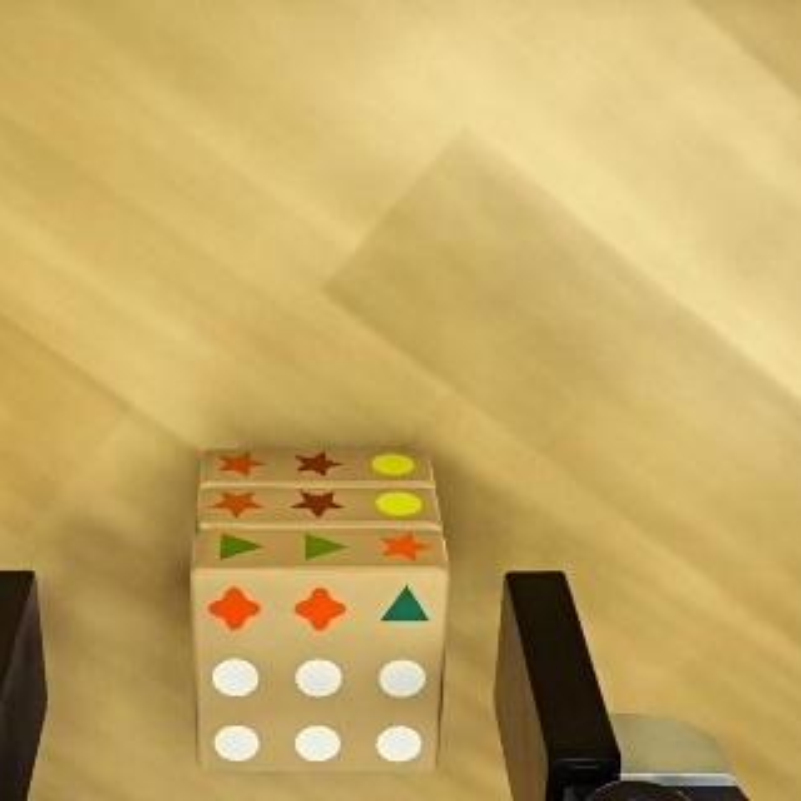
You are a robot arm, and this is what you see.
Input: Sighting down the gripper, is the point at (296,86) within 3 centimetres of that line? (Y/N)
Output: N
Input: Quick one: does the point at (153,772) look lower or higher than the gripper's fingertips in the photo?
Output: Lower
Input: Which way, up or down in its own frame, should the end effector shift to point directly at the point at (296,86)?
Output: Up
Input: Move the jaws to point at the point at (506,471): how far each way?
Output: Right: 3.1 centimetres / up: 1.5 centimetres
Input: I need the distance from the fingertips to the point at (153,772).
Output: 4.3 centimetres
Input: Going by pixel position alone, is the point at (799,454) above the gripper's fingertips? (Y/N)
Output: Y
